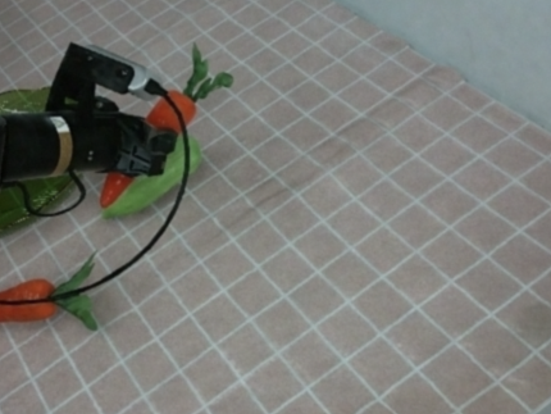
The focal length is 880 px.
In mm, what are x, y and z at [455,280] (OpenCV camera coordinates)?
(156, 63, 771)

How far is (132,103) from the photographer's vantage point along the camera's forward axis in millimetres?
1068

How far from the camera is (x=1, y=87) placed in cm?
117.4

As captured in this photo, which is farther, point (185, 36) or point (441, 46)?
point (185, 36)

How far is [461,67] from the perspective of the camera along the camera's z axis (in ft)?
3.079

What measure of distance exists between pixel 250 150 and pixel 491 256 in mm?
297

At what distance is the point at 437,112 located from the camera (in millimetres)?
915

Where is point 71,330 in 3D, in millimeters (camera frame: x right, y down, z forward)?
(-199, 120, 845)

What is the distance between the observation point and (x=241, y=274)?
0.838 metres

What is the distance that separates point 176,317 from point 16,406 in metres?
0.170

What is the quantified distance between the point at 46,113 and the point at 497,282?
0.414 metres

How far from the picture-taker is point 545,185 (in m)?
0.814

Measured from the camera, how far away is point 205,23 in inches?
44.90

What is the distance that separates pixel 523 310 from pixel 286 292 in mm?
208

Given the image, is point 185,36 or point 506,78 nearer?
point 506,78

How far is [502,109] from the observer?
89.3 cm
